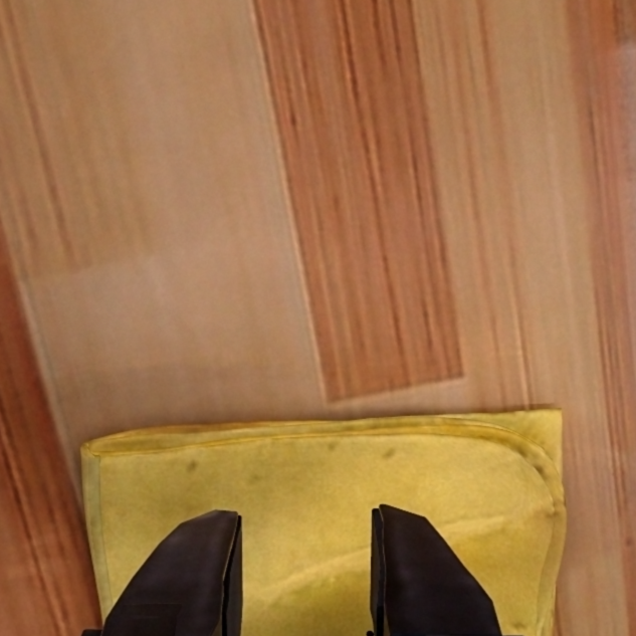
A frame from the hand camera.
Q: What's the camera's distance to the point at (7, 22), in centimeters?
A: 17.0
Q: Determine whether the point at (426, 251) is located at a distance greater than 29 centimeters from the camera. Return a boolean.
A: False
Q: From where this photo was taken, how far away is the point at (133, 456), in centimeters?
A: 18.5
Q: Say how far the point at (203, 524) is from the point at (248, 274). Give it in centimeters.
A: 5.4
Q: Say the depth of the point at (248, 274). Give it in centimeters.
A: 18.5
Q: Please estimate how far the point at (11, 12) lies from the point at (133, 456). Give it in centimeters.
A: 9.3
